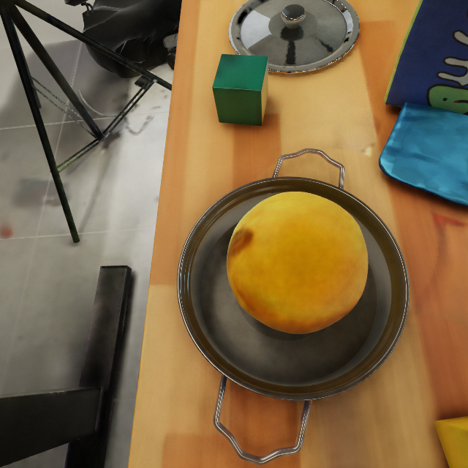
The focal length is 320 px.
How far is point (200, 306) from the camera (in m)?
0.162
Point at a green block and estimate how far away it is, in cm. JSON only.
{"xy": [248, 101], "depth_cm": 19.4}
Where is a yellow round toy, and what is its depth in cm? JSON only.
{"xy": [316, 254], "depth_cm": 11.1}
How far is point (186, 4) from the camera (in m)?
0.272
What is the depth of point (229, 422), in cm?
14.6
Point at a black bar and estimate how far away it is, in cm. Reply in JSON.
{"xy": [54, 423], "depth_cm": 51.3}
